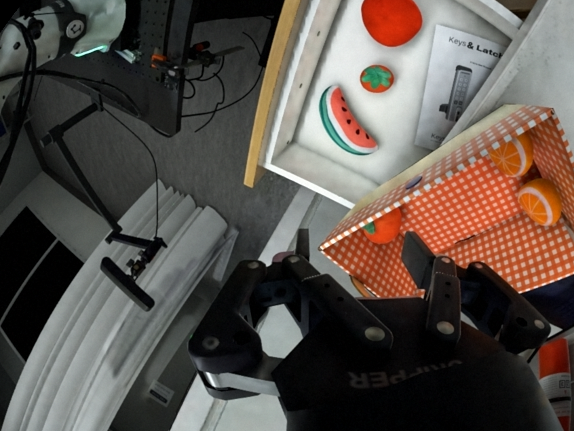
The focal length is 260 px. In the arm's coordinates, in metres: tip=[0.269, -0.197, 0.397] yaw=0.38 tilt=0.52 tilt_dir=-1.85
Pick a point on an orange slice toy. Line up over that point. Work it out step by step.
Orange slice toy: pixel (540, 193)
Where the gripper would land: (394, 103)
Gap right in the picture ≈ 0.169 m
Gap up in the picture ≈ 0.027 m (as if seen from straight overhead; perspective puts the point's pixel below the landing spot)
Picture right, in the arm's axes = (cos(yaw), sin(yaw)) = (cos(0.38), sin(0.38)) = (0.929, 0.371)
Picture up, in the arm's axes = (-sin(yaw), cos(yaw)) = (-0.371, 0.929)
Move = gap right × picture right + gap up × picture up = 0.169 × (0.929, 0.371) + 0.027 × (-0.371, 0.929) = (0.147, 0.088) m
New position = tip + move = (0.269, -0.197) + (0.147, 0.088) = (0.416, -0.109) m
Distance to move = √(0.147² + 0.088²) = 0.171 m
Lined up to begin with (within 0.02 m)? 0.171 ≥ 0.02, so no
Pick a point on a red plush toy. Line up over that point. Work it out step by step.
Red plush toy: pixel (383, 7)
Where the gripper would land: (394, 103)
Gap right in the picture ≈ -0.028 m
Gap up in the picture ≈ 0.150 m
Picture right, in the arm's axes = (cos(yaw), sin(yaw)) = (cos(0.38), sin(0.38)) = (0.929, 0.371)
Picture up, in the arm's axes = (-sin(yaw), cos(yaw)) = (-0.371, 0.929)
Move = gap right × picture right + gap up × picture up = -0.028 × (0.929, 0.371) + 0.150 × (-0.371, 0.929) = (-0.082, 0.129) m
New position = tip + move = (0.269, -0.197) + (-0.082, 0.129) = (0.187, -0.068) m
Distance to move = √((-0.082)² + 0.129²) = 0.153 m
Lined up to begin with (within 0.02 m)? 0.153 ≥ 0.02, so no
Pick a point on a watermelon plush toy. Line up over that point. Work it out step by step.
Watermelon plush toy: pixel (356, 141)
Where the gripper would land: (394, 103)
Gap right in the picture ≈ -0.047 m
Gap up in the picture ≈ -0.062 m
Picture right, in the arm's axes = (cos(yaw), sin(yaw)) = (cos(0.38), sin(0.38)) = (0.929, 0.371)
Picture up, in the arm's axes = (-sin(yaw), cos(yaw)) = (-0.371, 0.929)
Move = gap right × picture right + gap up × picture up = -0.047 × (0.929, 0.371) + (-0.062) × (-0.371, 0.929) = (-0.021, -0.075) m
New position = tip + move = (0.269, -0.197) + (-0.021, -0.075) = (0.248, -0.272) m
Distance to move = √((-0.021)² + (-0.075)²) = 0.078 m
Lined up to begin with (within 0.02 m)? 0.078 ≥ 0.02, so no
